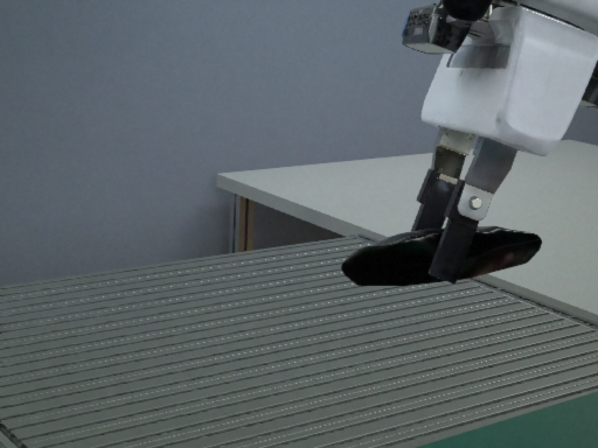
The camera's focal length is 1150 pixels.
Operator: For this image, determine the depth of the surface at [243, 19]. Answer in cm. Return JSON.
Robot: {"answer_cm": 261}
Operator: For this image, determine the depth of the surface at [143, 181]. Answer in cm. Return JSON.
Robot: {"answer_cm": 256}
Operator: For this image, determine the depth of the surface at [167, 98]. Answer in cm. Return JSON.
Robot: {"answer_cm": 254}
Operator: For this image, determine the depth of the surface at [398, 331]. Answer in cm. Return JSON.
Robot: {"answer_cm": 165}
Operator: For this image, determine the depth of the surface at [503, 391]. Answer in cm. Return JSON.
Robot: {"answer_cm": 145}
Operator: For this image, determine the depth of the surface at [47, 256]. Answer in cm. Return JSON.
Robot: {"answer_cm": 246}
